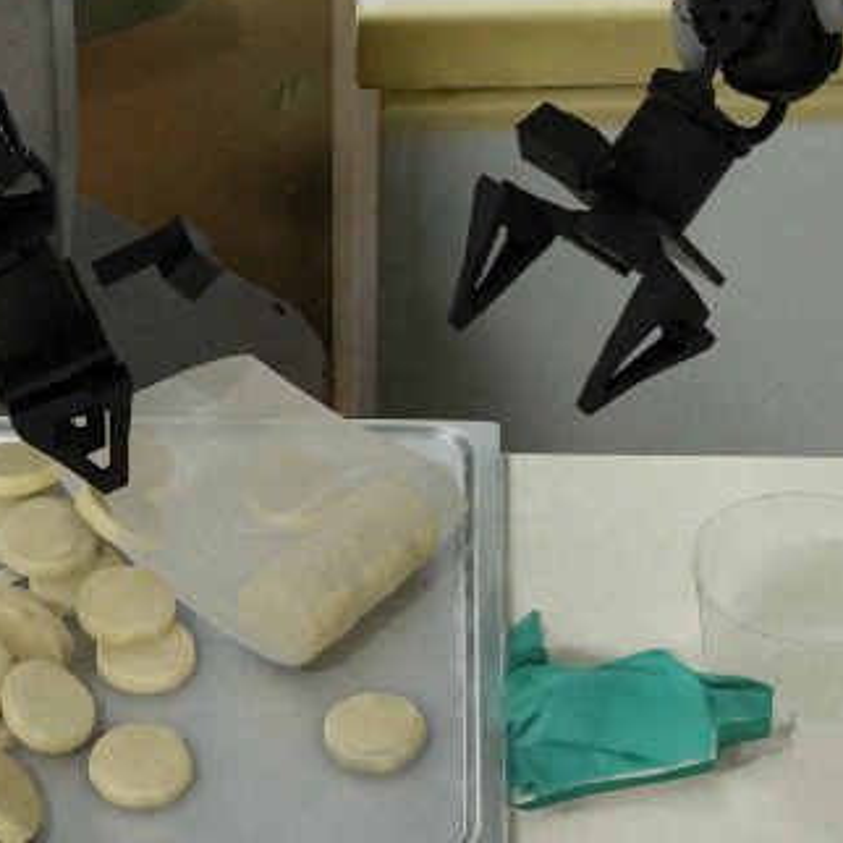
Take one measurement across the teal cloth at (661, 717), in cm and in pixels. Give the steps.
True size ≈ 14.3 cm
Edges: (500, 708), (772, 724)
Apparent size = √((772 − 500)² + (724 − 708)²) = 272 px
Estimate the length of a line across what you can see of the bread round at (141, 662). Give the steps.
True size ≈ 5.2 cm
Edges: (102, 675), (193, 647)
Apparent size = √((193 − 102)² + (675 − 647)²) = 95 px
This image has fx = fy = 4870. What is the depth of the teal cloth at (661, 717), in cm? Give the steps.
Depth = focal length × true size ÷ apparent size = 4870 × 14.3 ÷ 272 = 256.0 cm
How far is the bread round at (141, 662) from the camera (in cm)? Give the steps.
Depth = focal length × true size ÷ apparent size = 4870 × 5.2 ÷ 95 = 266.6 cm
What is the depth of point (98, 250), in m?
3.391
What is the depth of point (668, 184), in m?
2.511
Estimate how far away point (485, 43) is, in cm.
303.6
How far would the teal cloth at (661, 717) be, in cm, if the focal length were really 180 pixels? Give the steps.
Depth = focal length × true size ÷ apparent size = 180 × 14.3 ÷ 272 = 9.5 cm
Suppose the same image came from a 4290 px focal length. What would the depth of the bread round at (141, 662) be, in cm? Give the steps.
Depth = focal length × true size ÷ apparent size = 4290 × 5.2 ÷ 95 = 234.8 cm
